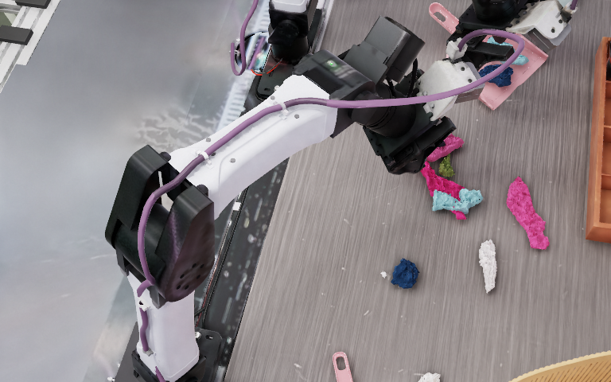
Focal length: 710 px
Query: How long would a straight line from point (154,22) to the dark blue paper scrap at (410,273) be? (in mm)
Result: ~683 mm
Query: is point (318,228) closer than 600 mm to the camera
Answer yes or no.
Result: No.
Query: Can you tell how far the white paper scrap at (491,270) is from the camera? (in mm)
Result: Maybe 1021 mm.
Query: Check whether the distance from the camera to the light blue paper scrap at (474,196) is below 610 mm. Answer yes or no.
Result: No.
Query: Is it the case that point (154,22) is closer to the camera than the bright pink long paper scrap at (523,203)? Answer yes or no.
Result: No.
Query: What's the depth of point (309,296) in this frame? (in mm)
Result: 1049 mm or so.
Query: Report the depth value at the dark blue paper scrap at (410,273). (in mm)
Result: Approximately 1029 mm.
